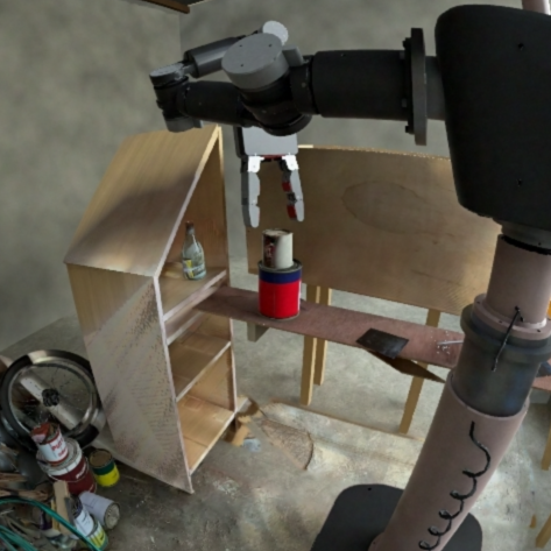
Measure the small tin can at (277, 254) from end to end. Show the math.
Physical span ≈ 7.5 cm
Edges: (277, 236), (277, 269)
Span in pixels = 269 - 236 = 33 px
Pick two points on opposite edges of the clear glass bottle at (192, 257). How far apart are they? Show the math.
Physical span ≈ 18.9 cm
Edges: (187, 220), (195, 279)
Span in pixels = √((195 - 187)² + (279 - 220)²) = 60 px
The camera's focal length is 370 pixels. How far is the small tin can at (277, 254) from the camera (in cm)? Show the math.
Distance = focal length · physical span / span in pixels = 370 · 7.5 / 33 = 84.1 cm
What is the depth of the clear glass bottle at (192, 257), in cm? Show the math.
Distance = focal length · physical span / span in pixels = 370 · 18.9 / 60 = 116.5 cm
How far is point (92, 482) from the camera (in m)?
1.29
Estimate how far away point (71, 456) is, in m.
1.19
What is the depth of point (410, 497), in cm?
61.0
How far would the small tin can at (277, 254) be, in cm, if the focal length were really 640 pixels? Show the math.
Distance = focal length · physical span / span in pixels = 640 · 7.5 / 33 = 145.5 cm
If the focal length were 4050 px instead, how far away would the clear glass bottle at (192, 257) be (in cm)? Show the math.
Distance = focal length · physical span / span in pixels = 4050 · 18.9 / 60 = 1275.8 cm
